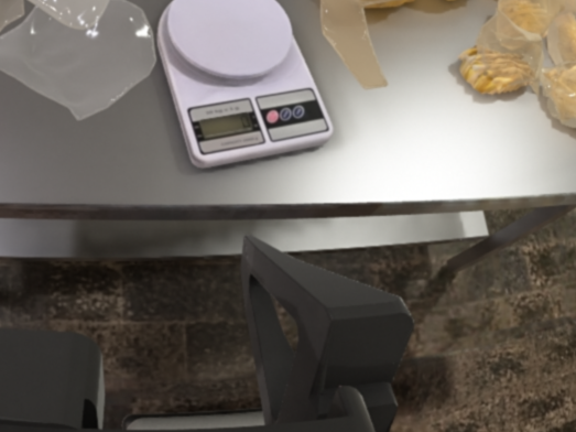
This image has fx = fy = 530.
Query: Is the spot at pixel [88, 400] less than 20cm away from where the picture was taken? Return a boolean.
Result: True
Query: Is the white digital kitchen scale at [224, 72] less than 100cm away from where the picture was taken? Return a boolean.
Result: True
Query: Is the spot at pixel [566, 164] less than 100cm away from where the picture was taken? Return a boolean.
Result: True
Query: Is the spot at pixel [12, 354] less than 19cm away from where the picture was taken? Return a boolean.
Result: True
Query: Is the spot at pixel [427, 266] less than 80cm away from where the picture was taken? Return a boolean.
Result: False
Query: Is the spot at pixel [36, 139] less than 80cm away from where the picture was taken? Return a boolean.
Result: True
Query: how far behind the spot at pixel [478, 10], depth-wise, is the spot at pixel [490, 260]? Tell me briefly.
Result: It's 89.5cm farther away.
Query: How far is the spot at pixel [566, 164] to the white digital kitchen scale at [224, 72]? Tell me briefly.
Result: I'd say 49.0cm.
